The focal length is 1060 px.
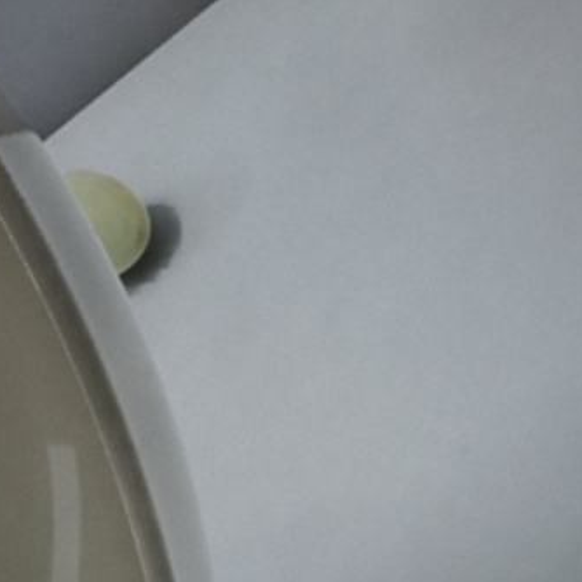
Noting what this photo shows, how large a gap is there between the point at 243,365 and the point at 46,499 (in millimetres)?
244

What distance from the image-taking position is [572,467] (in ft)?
0.830

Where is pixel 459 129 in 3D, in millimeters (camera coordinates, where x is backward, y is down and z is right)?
(-340, -51, 53)

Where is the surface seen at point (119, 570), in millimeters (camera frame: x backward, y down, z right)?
(-116, 31, -19)

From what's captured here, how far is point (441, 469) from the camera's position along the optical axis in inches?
11.03

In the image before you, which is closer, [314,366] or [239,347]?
[314,366]

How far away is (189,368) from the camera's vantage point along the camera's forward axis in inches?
15.10

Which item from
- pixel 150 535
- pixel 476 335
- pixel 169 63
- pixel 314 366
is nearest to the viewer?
pixel 150 535

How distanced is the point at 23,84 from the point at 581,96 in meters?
0.335

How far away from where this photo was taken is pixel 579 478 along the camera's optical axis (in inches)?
9.86

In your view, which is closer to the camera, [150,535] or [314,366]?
[150,535]

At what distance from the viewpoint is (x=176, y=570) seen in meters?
0.083

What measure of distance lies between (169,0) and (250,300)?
0.657 feet

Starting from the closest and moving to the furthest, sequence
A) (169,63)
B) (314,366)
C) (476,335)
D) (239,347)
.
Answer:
(476,335), (314,366), (239,347), (169,63)

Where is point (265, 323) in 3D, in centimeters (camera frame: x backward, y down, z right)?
(-36.4, 1.1, -0.9)

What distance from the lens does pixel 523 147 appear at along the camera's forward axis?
1.036 ft

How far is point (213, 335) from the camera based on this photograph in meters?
0.382

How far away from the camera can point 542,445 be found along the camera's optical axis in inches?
10.31

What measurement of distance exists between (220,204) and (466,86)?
11.6 cm

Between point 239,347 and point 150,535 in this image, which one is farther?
point 239,347

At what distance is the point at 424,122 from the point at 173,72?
0.190 metres

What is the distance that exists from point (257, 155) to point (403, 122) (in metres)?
0.076

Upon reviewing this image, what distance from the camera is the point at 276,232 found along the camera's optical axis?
385mm
